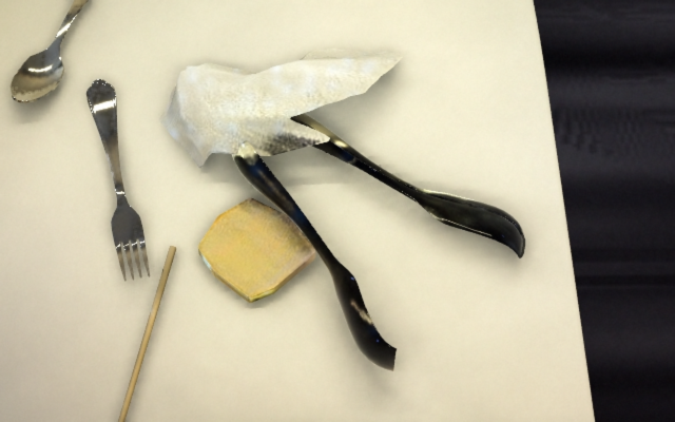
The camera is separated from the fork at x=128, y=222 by 1.45 m.
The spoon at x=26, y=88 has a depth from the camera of 1.49 m.
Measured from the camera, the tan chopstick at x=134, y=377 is 1.39 m away.
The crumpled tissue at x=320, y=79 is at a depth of 1.48 m.
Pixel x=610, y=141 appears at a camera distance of 2.36 m.
